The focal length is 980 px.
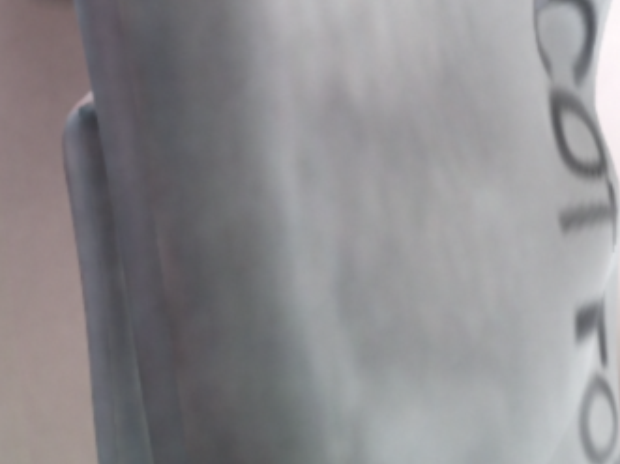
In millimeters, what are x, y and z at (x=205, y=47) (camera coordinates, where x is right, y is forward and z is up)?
(-10, 92, 17)

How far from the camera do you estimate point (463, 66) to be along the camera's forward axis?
0.137 m

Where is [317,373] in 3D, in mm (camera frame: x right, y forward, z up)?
(1, 104, -15)

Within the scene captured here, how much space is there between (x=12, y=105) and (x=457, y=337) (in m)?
0.216

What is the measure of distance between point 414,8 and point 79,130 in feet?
0.146

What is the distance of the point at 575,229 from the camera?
169mm

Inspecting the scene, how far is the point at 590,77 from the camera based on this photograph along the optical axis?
21.8 cm

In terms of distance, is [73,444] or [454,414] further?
[73,444]

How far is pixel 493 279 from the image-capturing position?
136 mm

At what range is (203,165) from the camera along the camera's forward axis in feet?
0.316

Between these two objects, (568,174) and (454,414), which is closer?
(454,414)

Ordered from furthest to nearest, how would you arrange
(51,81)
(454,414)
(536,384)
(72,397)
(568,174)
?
(72,397), (51,81), (568,174), (536,384), (454,414)

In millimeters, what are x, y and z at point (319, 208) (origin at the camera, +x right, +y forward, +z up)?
(1, 105, 3)

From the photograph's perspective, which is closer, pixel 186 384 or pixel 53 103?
pixel 186 384

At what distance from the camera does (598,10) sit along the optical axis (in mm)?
212

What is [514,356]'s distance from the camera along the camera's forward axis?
142 mm

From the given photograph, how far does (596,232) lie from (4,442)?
0.213 m

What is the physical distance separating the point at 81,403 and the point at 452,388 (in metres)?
0.254

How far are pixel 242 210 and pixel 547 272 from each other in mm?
72

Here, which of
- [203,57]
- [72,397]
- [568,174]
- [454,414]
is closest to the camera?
[203,57]

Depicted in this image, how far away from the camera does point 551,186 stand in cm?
16.4

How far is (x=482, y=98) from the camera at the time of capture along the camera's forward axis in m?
0.142

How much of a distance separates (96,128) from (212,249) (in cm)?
2.5
